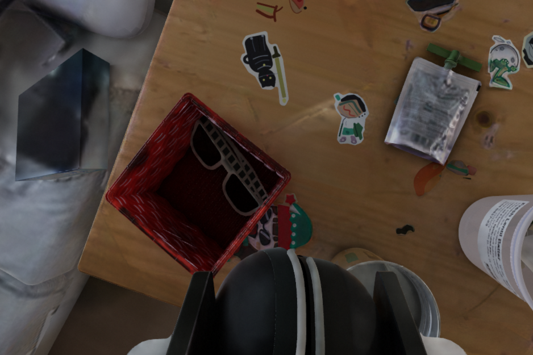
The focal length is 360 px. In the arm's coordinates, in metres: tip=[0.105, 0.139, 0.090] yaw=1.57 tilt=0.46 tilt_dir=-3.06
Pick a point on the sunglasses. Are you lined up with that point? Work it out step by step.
Sunglasses: at (239, 178)
Where the gripper would land: (295, 270)
Gap right in the picture ~ -0.064 m
Gap up in the picture ~ 0.039 m
Picture right, in the arm's axes = (cos(yaw), sin(yaw)) = (cos(1.57), sin(1.57)) = (0.001, 1.000)
Picture up, in the arm's axes = (-sin(yaw), cos(yaw)) = (-1.000, 0.001)
Move = gap right * picture right + gap up * picture up = -0.064 * (0.001, 1.000) + 0.039 * (-1.000, 0.001) = (-0.039, -0.064) m
Target = tip + move = (0.105, 0.139) + (-0.039, -0.064) = (0.066, 0.075) m
Length of the move = sqrt((-0.039)**2 + (-0.064)**2) = 0.075 m
Lined up (within 0.02 m)? 0.075 >= 0.02, so no
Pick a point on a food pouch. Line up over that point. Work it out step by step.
Food pouch: at (428, 85)
Where the gripper would land: (295, 270)
Gap right in the picture ~ 0.148 m
Gap up in the picture ~ 0.145 m
Picture right, in the arm's axes = (cos(yaw), sin(yaw)) = (cos(1.57), sin(1.57)) = (0.001, 1.000)
Picture up, in the arm's axes = (-sin(yaw), cos(yaw)) = (-1.000, 0.001)
Move = gap right * picture right + gap up * picture up = 0.148 * (0.001, 1.000) + 0.145 * (-1.000, 0.001) = (-0.145, 0.148) m
Target = tip + move = (0.105, 0.139) + (-0.145, 0.148) = (-0.040, 0.287) m
Length of the move = sqrt((-0.145)**2 + 0.148**2) = 0.207 m
Lined up before the move (within 0.02 m)? 0.207 >= 0.02, so no
